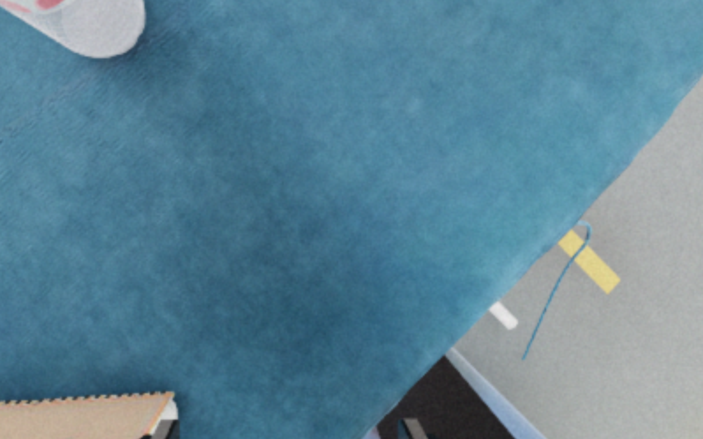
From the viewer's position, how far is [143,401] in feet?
1.096

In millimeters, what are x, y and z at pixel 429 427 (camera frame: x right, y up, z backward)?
(87, -254, -635)

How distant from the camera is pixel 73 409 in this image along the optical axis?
0.320 meters

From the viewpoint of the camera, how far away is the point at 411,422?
0.192 metres

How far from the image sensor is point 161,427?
174 millimetres

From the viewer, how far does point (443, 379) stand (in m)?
0.696

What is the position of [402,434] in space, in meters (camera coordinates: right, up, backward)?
(0.016, -0.079, -0.190)

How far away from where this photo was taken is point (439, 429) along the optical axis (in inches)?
24.42

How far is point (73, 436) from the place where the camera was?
0.927 feet

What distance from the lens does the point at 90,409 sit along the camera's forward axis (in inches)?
12.59

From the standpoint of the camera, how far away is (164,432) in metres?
0.170
